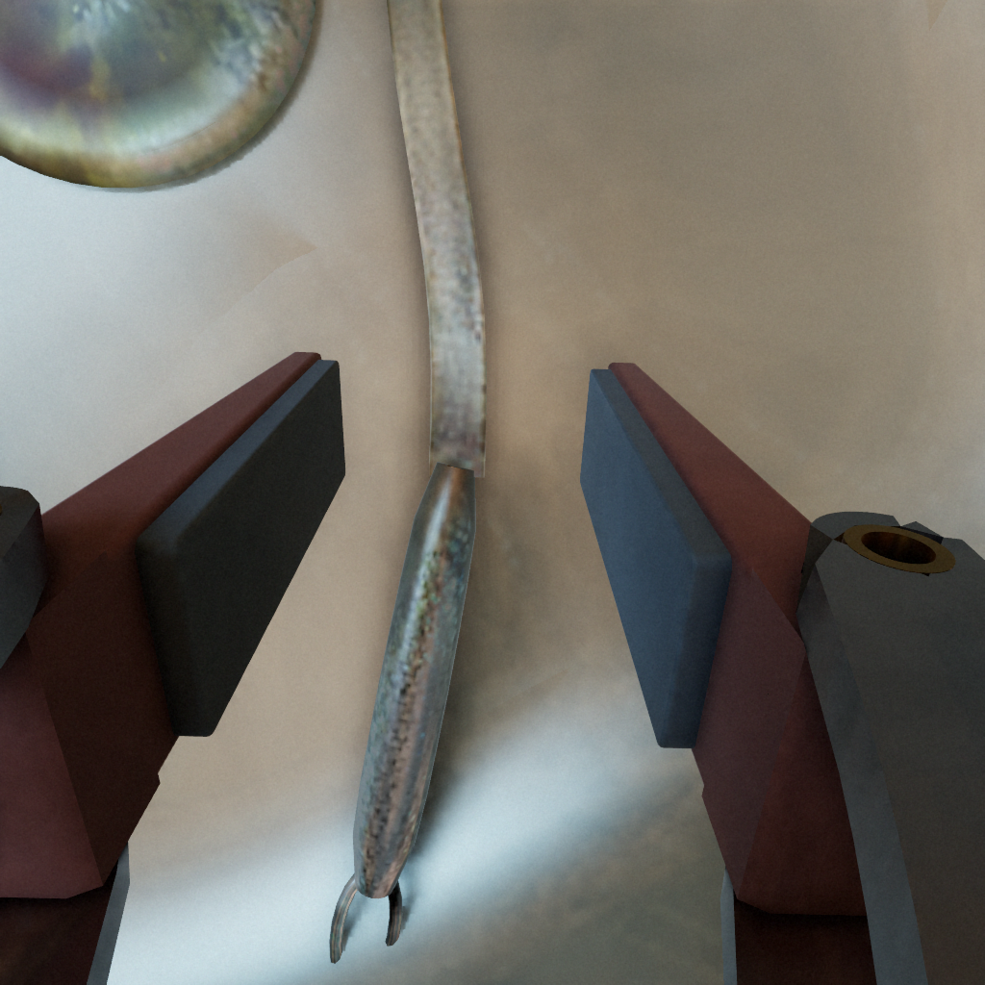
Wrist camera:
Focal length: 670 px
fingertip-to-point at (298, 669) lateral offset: 0.04 metres to the left
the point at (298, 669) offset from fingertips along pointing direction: 0.03 metres
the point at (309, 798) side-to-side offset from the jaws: 0.04 metres to the left
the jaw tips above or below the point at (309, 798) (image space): above
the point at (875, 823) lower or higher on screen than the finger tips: lower
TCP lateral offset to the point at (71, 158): 0.08 metres to the left
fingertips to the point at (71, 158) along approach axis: 0.05 metres
